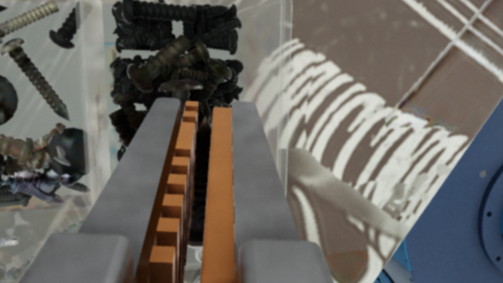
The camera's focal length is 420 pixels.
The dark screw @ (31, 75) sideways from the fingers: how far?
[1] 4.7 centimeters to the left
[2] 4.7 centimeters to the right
[1]

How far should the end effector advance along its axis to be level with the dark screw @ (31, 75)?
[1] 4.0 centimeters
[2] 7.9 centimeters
[1]

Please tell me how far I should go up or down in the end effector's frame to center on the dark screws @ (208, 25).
1.0 centimeters up

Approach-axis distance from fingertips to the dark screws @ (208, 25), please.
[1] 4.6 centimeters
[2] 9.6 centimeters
[1]

